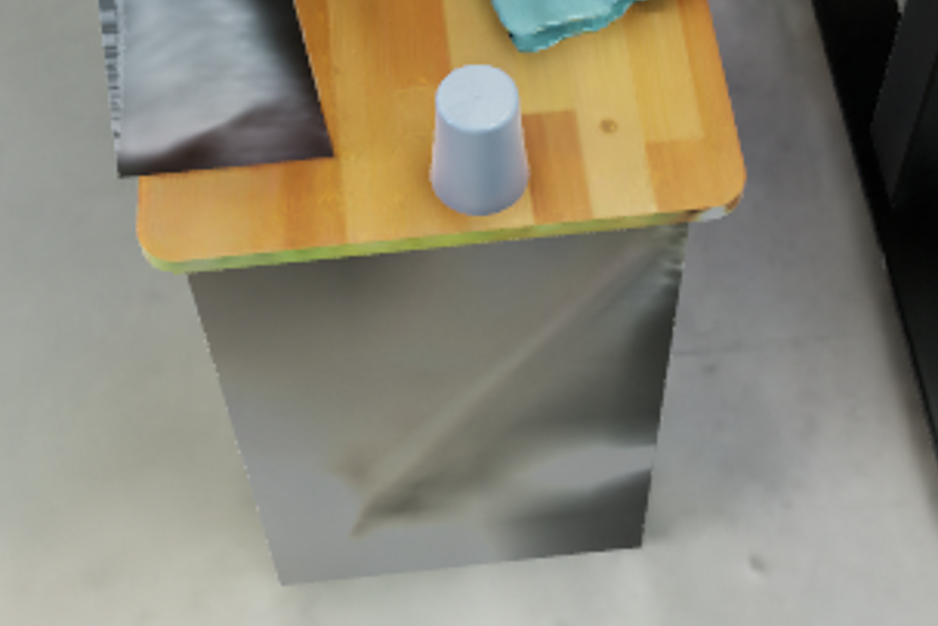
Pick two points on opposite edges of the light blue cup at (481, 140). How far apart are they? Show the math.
True size ≈ 4.2 cm
Edges: (435, 140), (524, 140)
Apparent size = 524 - 435 = 89 px
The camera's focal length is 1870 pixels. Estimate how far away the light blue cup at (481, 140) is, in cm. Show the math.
Depth = focal length · true size / apparent size = 1870 · 4.2 / 89 = 88.2 cm
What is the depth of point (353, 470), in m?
1.231
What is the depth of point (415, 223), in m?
0.900
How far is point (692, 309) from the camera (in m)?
1.514
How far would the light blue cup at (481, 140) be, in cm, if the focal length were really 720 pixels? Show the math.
Depth = focal length · true size / apparent size = 720 · 4.2 / 89 = 34.0 cm
